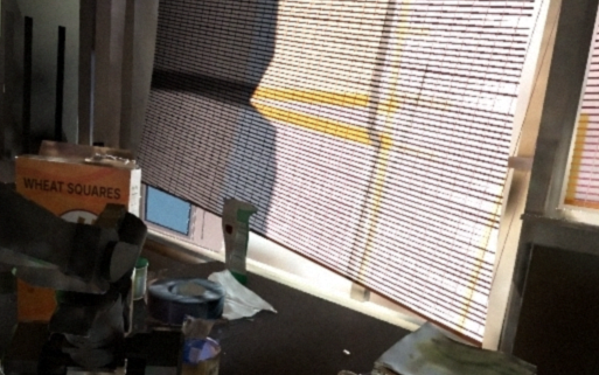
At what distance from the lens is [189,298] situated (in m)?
0.846

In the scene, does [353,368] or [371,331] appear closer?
[353,368]

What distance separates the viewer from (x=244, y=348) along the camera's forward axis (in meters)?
0.771

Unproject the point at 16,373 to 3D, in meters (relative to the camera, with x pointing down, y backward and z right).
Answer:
(0.193, -0.437, -0.293)

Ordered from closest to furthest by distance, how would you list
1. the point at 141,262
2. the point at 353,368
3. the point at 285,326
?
the point at 353,368, the point at 285,326, the point at 141,262

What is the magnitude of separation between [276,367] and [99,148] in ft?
1.528

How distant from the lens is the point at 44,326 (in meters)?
0.469

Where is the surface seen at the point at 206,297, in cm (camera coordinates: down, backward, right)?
(21.7, -86.3, -18.4)

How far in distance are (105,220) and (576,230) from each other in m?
1.217

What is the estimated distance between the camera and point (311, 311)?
100.2cm

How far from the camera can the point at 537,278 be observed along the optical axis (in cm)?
129.6

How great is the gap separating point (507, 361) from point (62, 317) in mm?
590

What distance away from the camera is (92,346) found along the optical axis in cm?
41.7

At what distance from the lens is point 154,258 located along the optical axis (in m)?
2.295

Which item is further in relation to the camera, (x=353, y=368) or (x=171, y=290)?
(x=171, y=290)

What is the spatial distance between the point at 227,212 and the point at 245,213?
0.064 m

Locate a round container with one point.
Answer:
[207,304]

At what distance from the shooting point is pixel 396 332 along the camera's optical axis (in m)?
0.945
